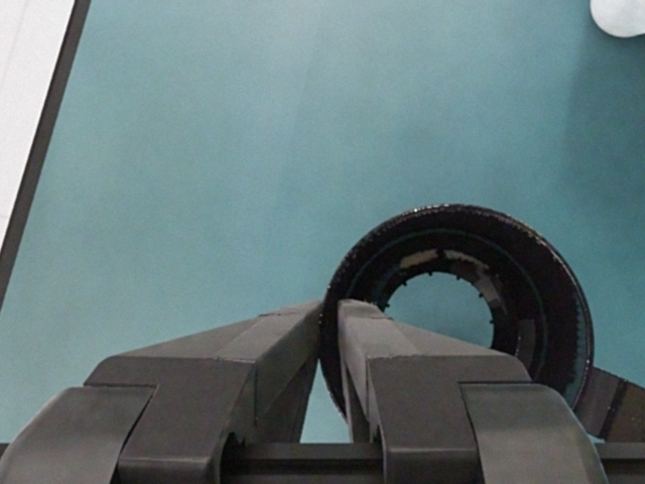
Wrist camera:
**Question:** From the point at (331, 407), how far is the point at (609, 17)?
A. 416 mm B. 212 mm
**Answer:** B

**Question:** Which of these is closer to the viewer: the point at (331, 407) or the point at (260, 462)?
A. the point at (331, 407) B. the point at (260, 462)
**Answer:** B

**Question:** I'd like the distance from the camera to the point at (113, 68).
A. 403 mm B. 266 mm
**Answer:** B

